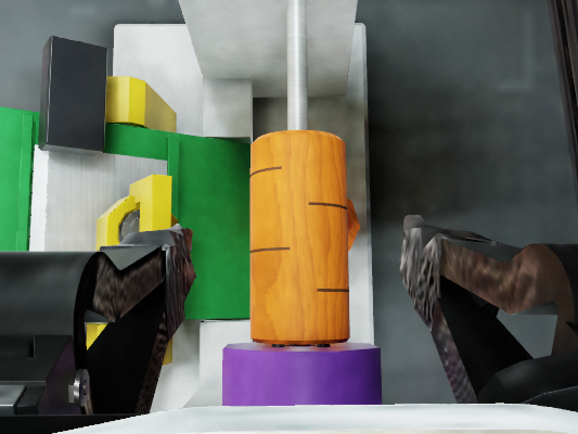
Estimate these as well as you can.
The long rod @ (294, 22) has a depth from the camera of 0.18 meters.
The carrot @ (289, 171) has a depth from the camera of 0.17 meters.
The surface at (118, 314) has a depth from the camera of 0.11 meters.
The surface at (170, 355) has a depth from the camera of 0.26 meters.
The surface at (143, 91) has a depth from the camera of 0.24 meters.
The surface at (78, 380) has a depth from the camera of 0.09 meters.
